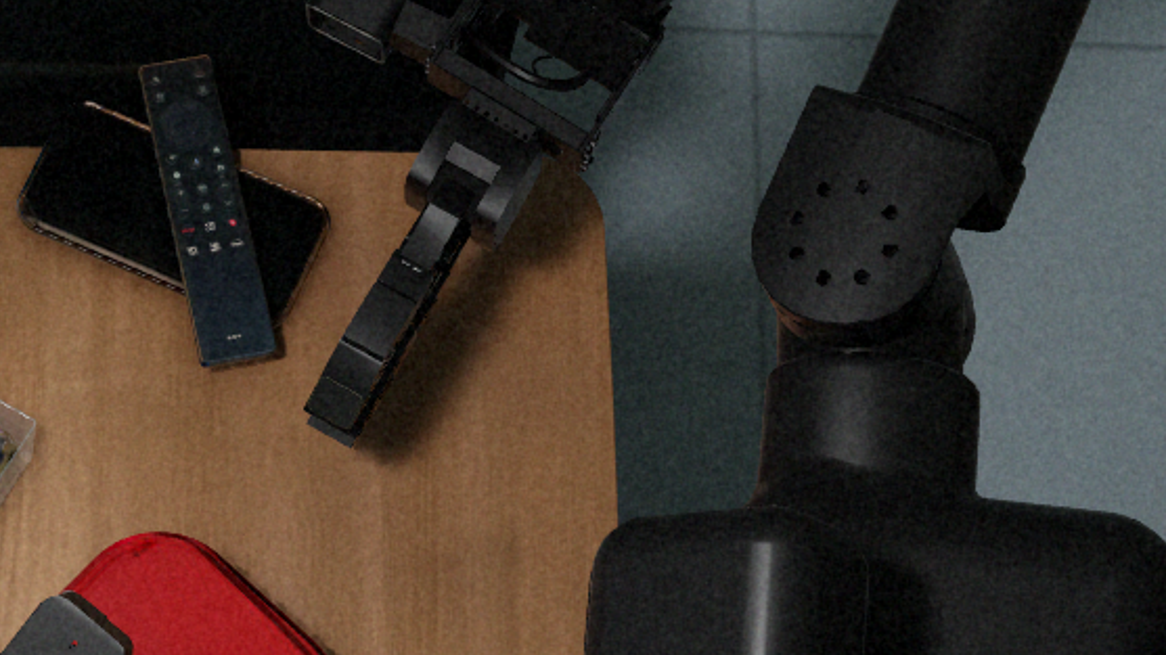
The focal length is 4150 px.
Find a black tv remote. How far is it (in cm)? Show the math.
Position in the image: (183, 170)
Edges: (175, 61), (240, 361)
Apparent size = √((240 − 175)² + (361 − 61)²) = 307 px
Real size ≈ 18.2 cm
Depth = focal length × real size / apparent size = 4150 × 18.2 / 307 = 246.0 cm
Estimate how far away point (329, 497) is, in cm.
231.0
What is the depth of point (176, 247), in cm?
231.2
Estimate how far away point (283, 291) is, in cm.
233.2
